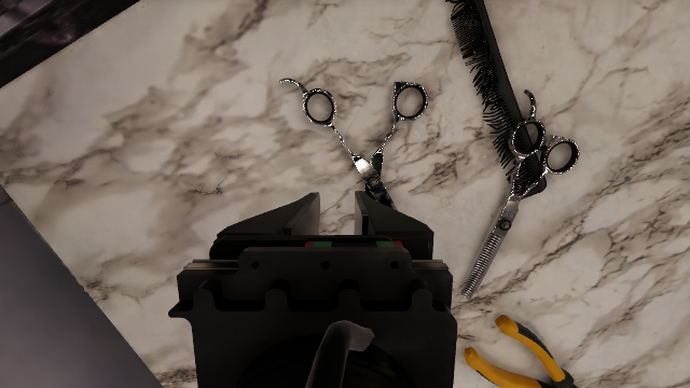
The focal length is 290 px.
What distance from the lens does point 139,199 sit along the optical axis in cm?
23.8

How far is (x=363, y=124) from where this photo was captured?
220mm

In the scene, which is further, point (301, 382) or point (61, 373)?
point (61, 373)

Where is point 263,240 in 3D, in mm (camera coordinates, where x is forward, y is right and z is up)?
(93, -26, -15)

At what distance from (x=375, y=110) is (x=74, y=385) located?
35.6 centimetres

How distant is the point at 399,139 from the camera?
22.3 cm

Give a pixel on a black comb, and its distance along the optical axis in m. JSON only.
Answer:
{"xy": [501, 80], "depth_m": 0.207}

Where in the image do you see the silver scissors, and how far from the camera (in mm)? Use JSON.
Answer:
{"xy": [494, 238], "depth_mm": 234}

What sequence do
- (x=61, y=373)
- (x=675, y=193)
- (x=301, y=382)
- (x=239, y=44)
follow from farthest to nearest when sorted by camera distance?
(x=61, y=373) > (x=675, y=193) > (x=239, y=44) > (x=301, y=382)

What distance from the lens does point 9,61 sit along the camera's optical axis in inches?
8.89

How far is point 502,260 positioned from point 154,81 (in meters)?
0.308

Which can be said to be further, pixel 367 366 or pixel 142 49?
pixel 142 49

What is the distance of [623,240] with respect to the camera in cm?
24.1

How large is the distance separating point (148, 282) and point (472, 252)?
0.282 meters

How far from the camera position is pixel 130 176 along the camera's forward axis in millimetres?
233

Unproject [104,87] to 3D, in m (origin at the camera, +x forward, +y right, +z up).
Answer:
(0.216, -0.178, 0.078)

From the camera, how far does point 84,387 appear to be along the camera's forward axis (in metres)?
0.268

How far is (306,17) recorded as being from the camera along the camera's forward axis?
0.664 feet

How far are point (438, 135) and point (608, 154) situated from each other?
0.131 m
